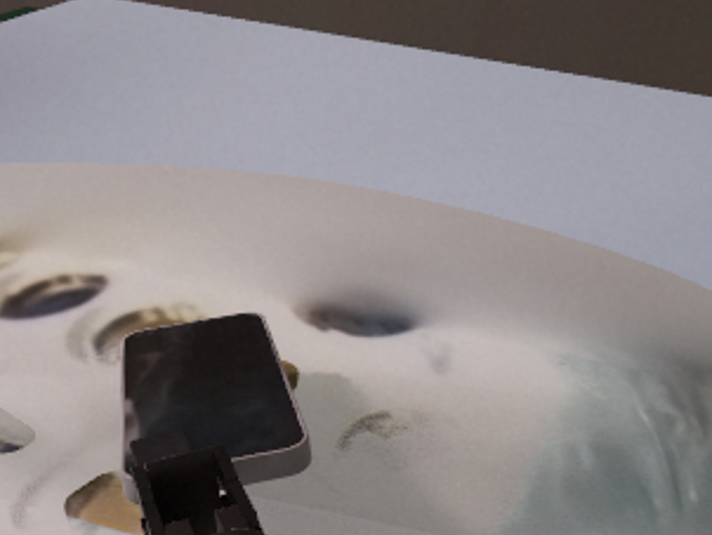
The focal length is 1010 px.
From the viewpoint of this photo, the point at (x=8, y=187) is 33 inches away.
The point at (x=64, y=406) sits 22 inches from the camera.
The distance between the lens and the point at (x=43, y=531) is 19 inches.
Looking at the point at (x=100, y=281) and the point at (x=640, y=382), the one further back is the point at (x=100, y=281).
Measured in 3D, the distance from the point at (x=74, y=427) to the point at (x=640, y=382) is 12 inches.
